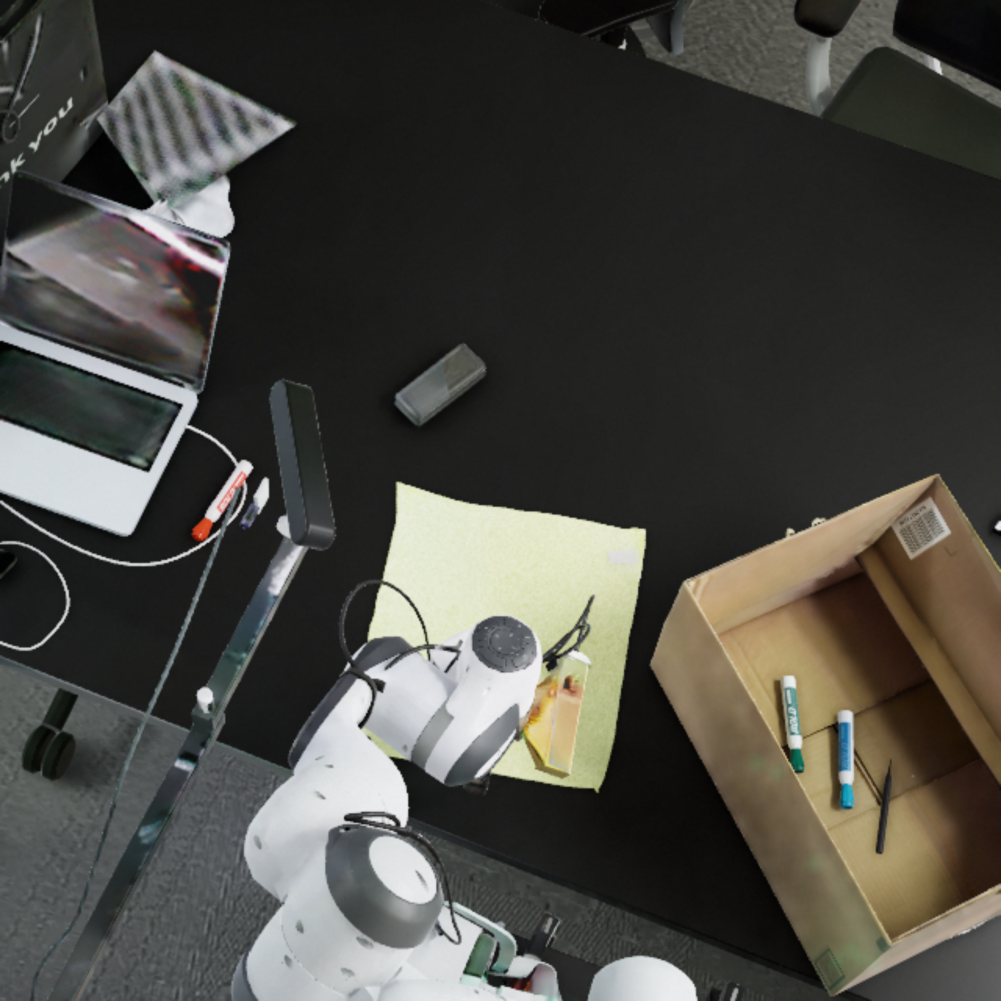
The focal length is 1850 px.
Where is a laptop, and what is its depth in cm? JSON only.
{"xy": [129, 394], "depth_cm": 244.4}
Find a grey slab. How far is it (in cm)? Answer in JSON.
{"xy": [418, 404], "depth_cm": 245.4}
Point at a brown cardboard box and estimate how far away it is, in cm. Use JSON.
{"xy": [815, 601], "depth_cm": 238.8}
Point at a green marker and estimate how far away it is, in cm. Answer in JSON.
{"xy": [792, 698], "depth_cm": 230.5}
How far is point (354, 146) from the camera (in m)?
2.677
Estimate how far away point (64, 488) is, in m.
2.375
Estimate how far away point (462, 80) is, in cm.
274.8
